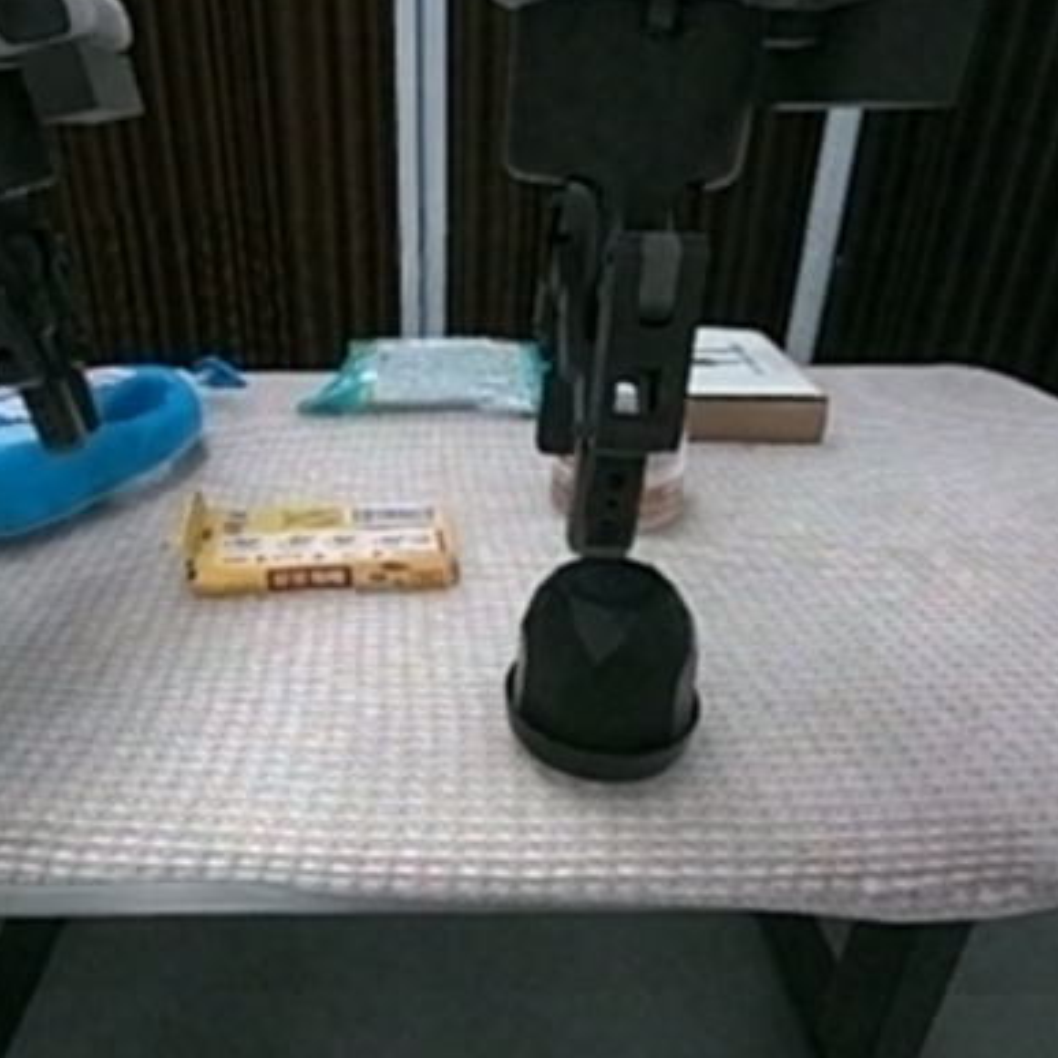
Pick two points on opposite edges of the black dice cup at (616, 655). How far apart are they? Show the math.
True span ~ 6.9 cm
Edge pixels: (516, 645), (697, 663)
Apparent span = sqrt((697 - 516)**2 + (663 - 645)**2) = 182 px
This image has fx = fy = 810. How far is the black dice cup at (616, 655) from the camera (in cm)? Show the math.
Depth = focal length * true span / apparent span = 810 * 6.9 / 182 = 30.7 cm
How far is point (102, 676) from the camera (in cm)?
39.0
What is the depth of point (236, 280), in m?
1.021
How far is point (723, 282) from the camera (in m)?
1.044
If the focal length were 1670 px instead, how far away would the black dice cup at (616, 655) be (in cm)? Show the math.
Depth = focal length * true span / apparent span = 1670 * 6.9 / 182 = 63.3 cm
